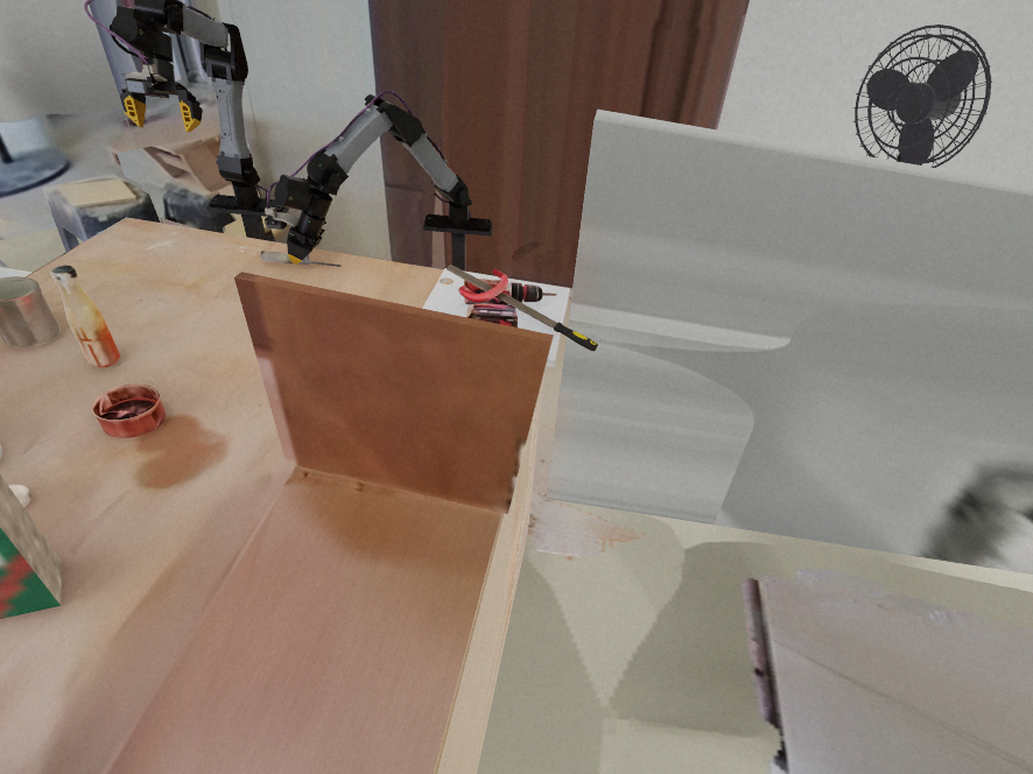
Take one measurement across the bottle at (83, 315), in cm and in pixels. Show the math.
Actual size ≈ 17.0 cm
Endpoints: (69, 286), (108, 365)
Size in the image = √((108 - 69)² + (365 - 286)²) = 88 px
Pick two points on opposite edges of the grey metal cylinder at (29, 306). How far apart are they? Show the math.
Actual size ≈ 14.1 cm
Endpoints: (29, 277), (29, 347)
Size in the image = 347 - 277 = 70 px
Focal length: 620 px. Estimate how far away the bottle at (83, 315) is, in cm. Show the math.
Depth = focal length × actual size / size in the image = 620 × 17.0 / 88 = 119.8 cm
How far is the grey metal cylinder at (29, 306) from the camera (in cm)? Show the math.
Depth = focal length × actual size / size in the image = 620 × 14.1 / 70 = 124.9 cm
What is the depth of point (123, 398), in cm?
117.5
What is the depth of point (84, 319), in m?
1.180
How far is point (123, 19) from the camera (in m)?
1.319
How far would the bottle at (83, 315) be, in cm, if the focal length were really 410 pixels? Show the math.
Depth = focal length × actual size / size in the image = 410 × 17.0 / 88 = 79.2 cm
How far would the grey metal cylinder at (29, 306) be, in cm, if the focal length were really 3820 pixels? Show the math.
Depth = focal length × actual size / size in the image = 3820 × 14.1 / 70 = 769.5 cm
